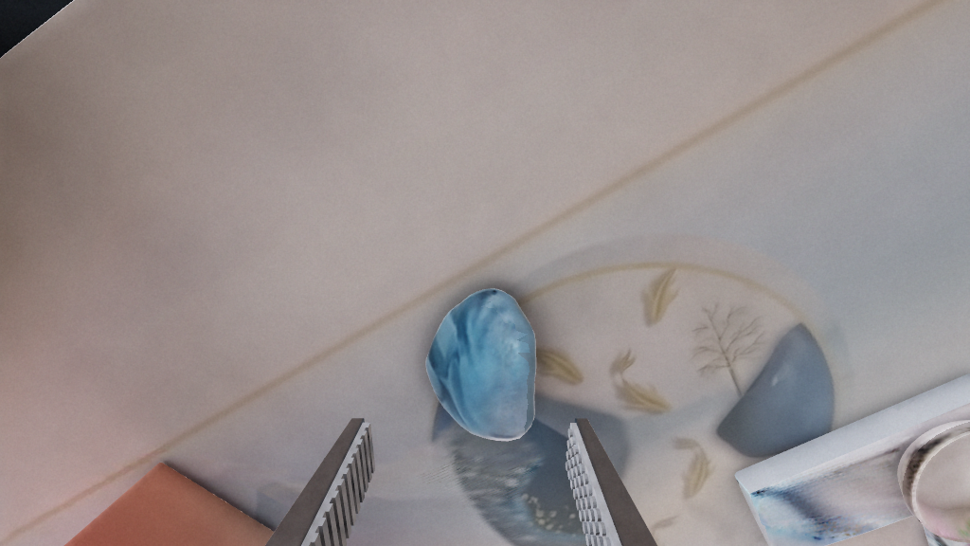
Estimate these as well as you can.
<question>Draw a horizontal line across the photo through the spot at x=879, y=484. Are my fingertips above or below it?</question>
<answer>Above.</answer>
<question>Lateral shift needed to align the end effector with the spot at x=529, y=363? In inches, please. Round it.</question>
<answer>1 in to the right.</answer>
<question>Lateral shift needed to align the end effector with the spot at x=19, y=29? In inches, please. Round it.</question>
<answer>11 in to the left.</answer>
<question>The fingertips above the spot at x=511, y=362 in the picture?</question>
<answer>No.</answer>
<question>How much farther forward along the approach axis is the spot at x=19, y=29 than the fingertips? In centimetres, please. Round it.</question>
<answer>~12 cm.</answer>
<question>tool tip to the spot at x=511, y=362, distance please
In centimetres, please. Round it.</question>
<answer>~3 cm.</answer>
